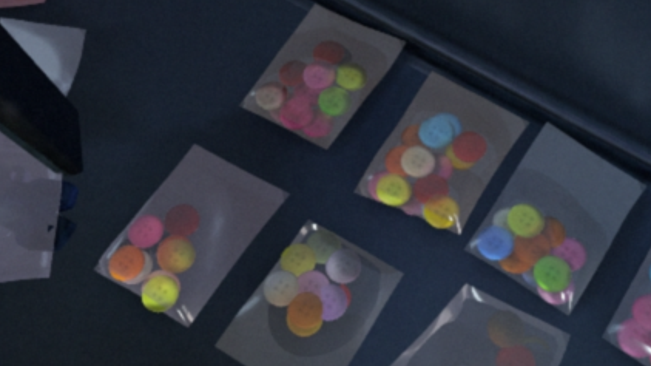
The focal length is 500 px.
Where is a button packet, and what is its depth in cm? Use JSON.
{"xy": [537, 235], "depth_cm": 20.6}
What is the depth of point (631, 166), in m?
0.231
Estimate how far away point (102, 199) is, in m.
0.226
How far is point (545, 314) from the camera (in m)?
0.205
